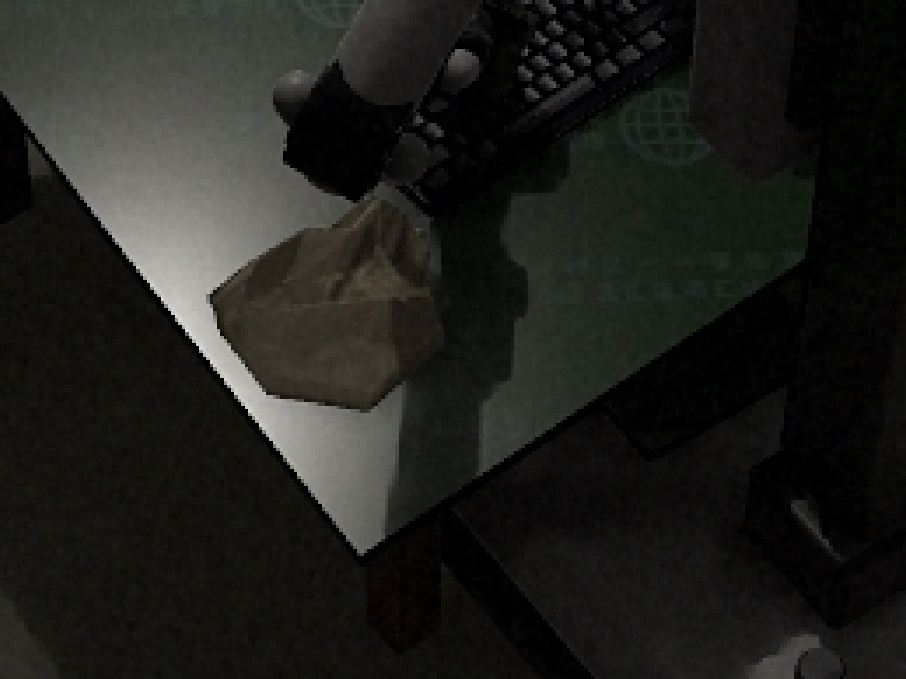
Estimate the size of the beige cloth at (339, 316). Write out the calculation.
Physical size ≈ 17.0 cm
Opposite edges: (252, 375), (430, 256)
Size in the image = √((430 − 252)² + (375 − 256)²) = 214 px
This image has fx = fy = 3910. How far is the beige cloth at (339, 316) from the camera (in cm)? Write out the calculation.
Depth = focal length × physical size / size in the image = 3910 × 17.0 / 214 = 310.6 cm
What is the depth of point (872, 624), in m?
3.16
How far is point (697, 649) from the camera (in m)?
3.14
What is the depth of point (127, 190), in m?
3.13
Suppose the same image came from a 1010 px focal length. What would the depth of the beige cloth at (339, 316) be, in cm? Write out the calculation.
Depth = focal length × physical size / size in the image = 1010 × 17.0 / 214 = 80.2 cm
